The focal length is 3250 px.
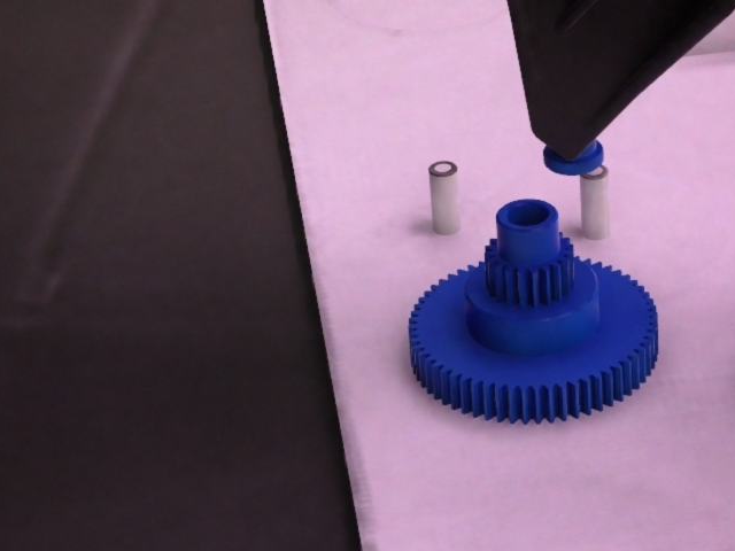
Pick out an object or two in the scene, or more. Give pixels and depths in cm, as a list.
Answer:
- small blue gear [512, 262]: 79.4 cm
- large blue round gear [621, 341]: 80.0 cm

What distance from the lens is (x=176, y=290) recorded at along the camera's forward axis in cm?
86.6

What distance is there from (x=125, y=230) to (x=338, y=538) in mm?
157

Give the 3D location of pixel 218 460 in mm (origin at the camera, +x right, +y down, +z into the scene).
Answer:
(-37, 46, 799)

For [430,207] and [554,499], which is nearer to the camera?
[554,499]

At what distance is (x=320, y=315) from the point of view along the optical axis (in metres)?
0.838

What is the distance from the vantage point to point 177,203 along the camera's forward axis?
0.904 m

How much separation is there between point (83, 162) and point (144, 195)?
0.084 feet

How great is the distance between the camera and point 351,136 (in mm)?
915

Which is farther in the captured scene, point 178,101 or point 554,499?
point 178,101

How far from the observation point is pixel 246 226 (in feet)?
2.923

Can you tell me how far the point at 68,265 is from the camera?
2.882 feet

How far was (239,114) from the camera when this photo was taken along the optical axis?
944 millimetres

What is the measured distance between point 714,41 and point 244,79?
0.139 m

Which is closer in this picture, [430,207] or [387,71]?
[430,207]

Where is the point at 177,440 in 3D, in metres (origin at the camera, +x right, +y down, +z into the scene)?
(-0.047, 0.041, 0.808)

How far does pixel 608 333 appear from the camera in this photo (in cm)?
80.4
